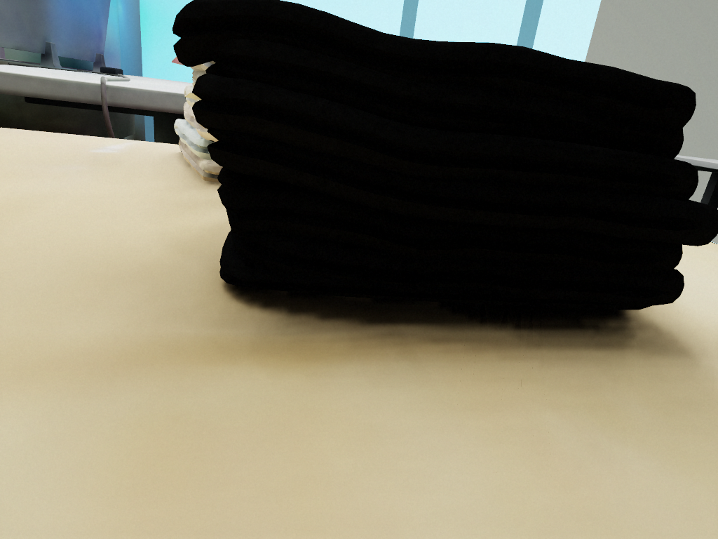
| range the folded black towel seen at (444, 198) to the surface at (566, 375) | 2.4 inches |
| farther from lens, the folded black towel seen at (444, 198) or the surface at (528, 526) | the folded black towel seen at (444, 198) |
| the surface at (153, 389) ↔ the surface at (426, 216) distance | 3.4 inches |
